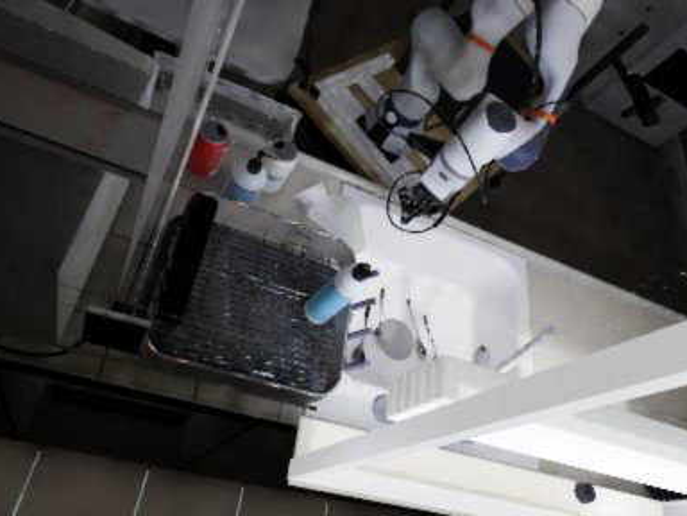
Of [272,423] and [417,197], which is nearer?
[272,423]

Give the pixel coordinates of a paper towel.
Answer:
(346, 228)

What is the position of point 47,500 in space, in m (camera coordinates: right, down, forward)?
(-0.826, 0.677, 1.514)

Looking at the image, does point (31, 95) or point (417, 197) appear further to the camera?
point (417, 197)

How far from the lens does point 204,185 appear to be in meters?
1.090

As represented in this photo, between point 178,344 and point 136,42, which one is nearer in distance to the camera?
point 178,344

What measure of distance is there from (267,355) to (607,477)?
88.3cm

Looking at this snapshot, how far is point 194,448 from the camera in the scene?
4.721 ft

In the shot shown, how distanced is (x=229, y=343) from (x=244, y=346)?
0.026 meters

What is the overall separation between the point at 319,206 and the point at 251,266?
0.797 feet

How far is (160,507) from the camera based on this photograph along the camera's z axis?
5.318 feet

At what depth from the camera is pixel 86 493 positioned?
5.115ft

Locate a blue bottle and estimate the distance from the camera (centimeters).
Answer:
(331, 289), 89.5 centimeters

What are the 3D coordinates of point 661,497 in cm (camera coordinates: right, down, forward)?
(75.9, 57.0, 123.8)

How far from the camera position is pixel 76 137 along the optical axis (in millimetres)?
627

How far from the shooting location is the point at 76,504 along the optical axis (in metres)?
1.538

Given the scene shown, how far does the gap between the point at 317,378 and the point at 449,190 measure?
0.442m

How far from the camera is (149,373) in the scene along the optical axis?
0.892m

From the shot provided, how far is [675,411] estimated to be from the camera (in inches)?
56.58
